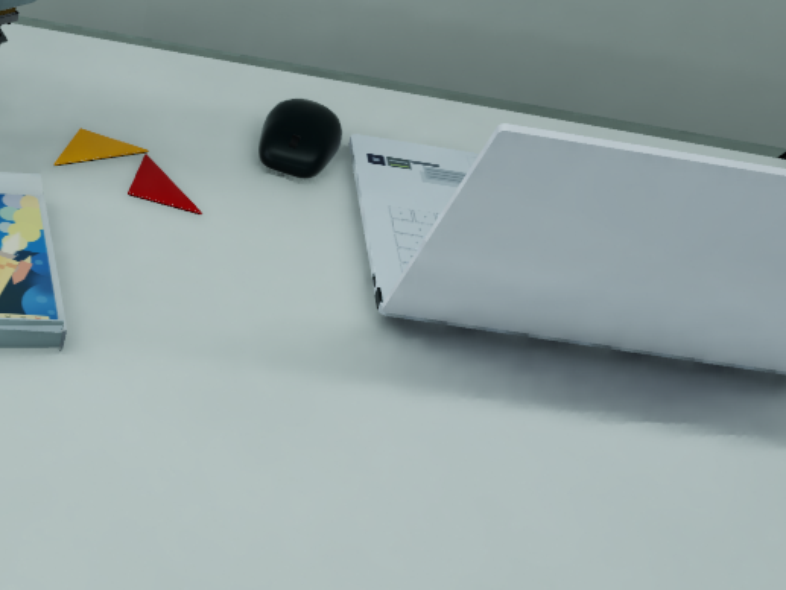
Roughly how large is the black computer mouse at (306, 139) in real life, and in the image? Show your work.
True span ~ 6.4 cm
Edge pixels: (263, 125), (337, 150)
Span in the image = sqrt((337 - 263)**2 + (150 - 125)**2) = 78 px
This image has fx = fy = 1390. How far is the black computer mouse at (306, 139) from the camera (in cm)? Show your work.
Depth = focal length * true span / span in the image = 1390 * 6.4 / 78 = 114.1 cm
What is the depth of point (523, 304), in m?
0.931
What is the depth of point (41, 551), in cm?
75.7
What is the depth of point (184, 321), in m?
0.938
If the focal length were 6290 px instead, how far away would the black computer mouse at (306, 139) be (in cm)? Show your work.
Depth = focal length * true span / span in the image = 6290 * 6.4 / 78 = 516.1 cm
